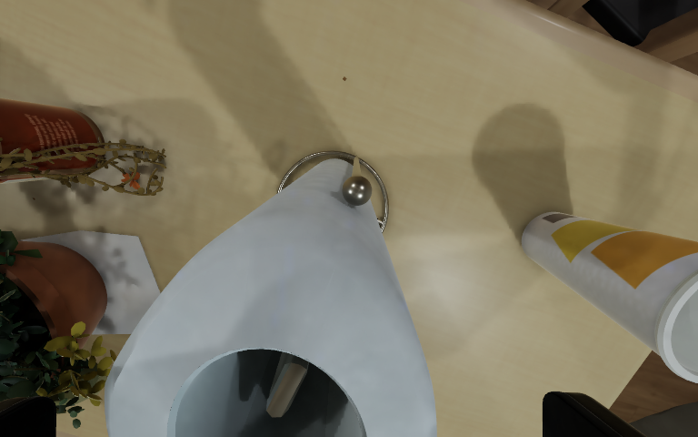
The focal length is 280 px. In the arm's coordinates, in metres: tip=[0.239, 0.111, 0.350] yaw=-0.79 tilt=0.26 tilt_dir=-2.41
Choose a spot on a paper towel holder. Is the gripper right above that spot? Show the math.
Paper towel holder: pixel (355, 189)
Going straight down, the gripper lands at: (345, 196)
Gap right in the picture ≈ 0.010 m
Gap up in the picture ≈ 0.041 m
Picture right, in the arm's axes = (cos(yaw), sin(yaw)) = (cos(-0.79), sin(-0.79)) = (0.704, -0.710)
Picture up, in the arm's axes = (-sin(yaw), cos(yaw)) = (0.710, 0.704)
Move = gap right * picture right + gap up * picture up = 0.010 * (0.704, -0.710) + 0.041 * (0.710, 0.704) = (0.036, 0.022) m
Goal = tip + move = (0.239, 0.111) + (0.036, 0.022) = (0.275, 0.133) m
Distance to move = sqrt(0.036^2 + 0.022^2) = 0.042 m
Lined up (within 0.02 m)? 0.042 >= 0.02, so no
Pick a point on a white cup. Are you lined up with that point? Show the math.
White cup: pixel (638, 279)
Going straight down, the gripper lands at: (345, 196)
Gap right in the picture ≈ 0.207 m
Gap up in the picture ≈ -0.034 m
Picture right, in the arm's axes = (cos(yaw), sin(yaw)) = (cos(-0.79), sin(-0.79)) = (0.704, -0.710)
Picture up, in the arm's axes = (-sin(yaw), cos(yaw)) = (0.710, 0.704)
Move = gap right * picture right + gap up * picture up = 0.207 * (0.704, -0.710) + (-0.034) * (0.710, 0.704) = (0.122, -0.171) m
Goal = tip + move = (0.239, 0.111) + (0.122, -0.171) = (0.361, -0.060) m
Distance to move = sqrt(0.122^2 + (-0.171)^2) = 0.210 m
Lined up (within 0.02 m)? 0.210 >= 0.02, so no
